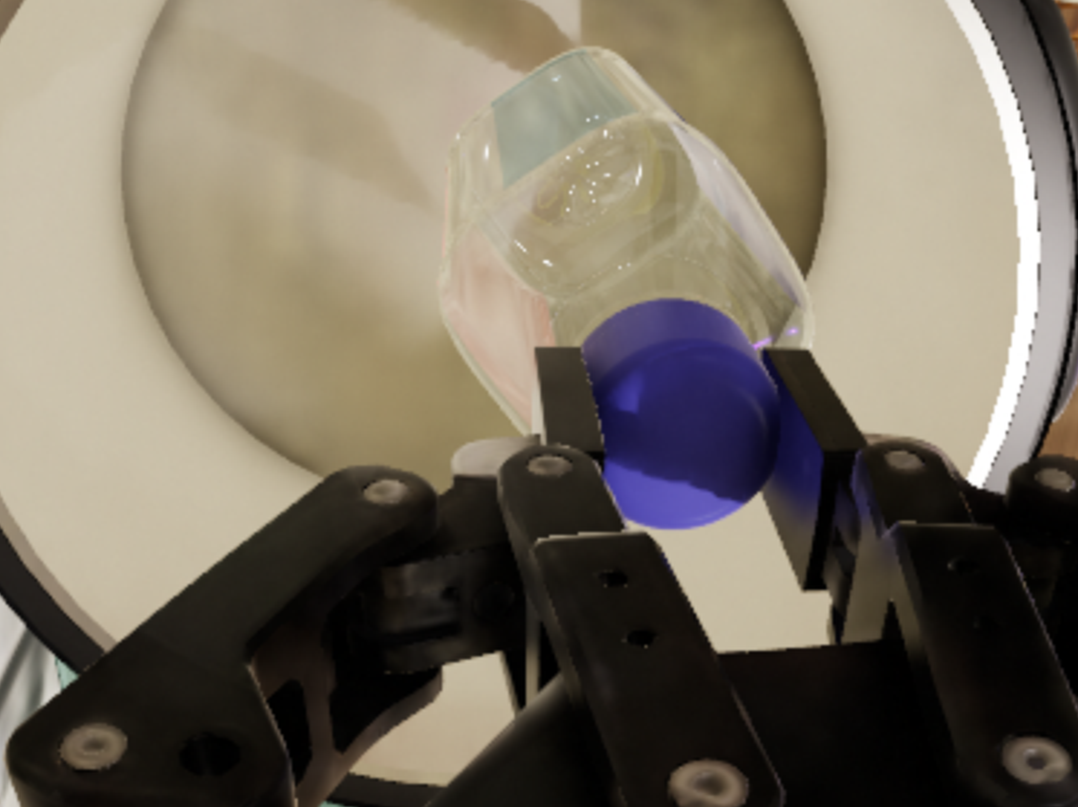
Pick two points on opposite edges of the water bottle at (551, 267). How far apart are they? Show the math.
True size ≈ 5.8 cm
Edges: (445, 321), (739, 174)
Size in the image = √((739 - 445)² + (321 - 174)²) = 329 px
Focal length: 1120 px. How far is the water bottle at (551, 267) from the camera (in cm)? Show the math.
Distance from the camera = focal length × true size / size in the image = 1120 × 5.8 / 329 = 19.7 cm
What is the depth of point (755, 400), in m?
0.15
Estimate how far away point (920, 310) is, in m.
0.28
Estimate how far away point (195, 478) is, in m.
0.32
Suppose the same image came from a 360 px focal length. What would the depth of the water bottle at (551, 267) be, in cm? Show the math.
Distance from the camera = focal length × true size / size in the image = 360 × 5.8 / 329 = 6.3 cm
